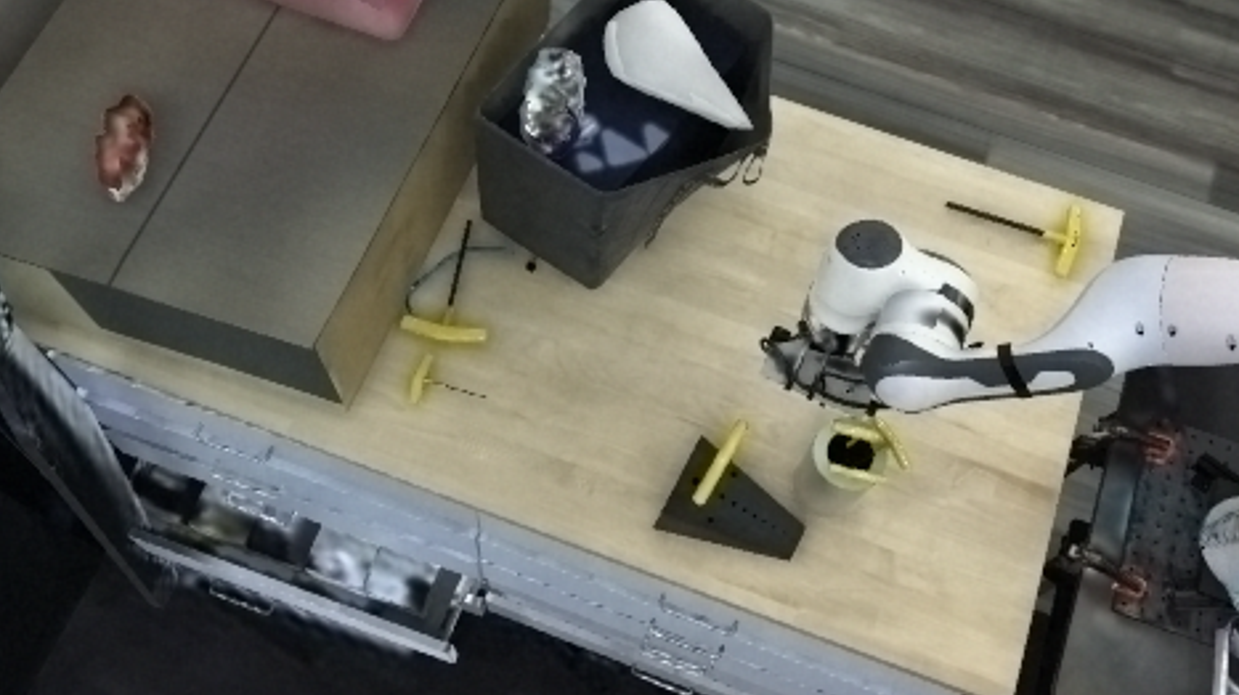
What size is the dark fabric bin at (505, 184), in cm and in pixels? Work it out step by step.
True size ≈ 50.1 cm
Opposite edges: (512, 239), (752, 0)
Size in pixels = √((752 − 512)² + (239 − 0)²) = 339 px
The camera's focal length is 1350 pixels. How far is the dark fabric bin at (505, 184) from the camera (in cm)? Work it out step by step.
Depth = focal length × true size / size in pixels = 1350 × 50.1 / 339 = 199.5 cm
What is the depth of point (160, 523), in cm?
249.7
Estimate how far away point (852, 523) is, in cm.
193.7
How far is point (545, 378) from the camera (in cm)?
201.2
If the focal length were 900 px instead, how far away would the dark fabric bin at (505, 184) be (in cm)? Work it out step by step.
Depth = focal length × true size / size in pixels = 900 × 50.1 / 339 = 133.0 cm
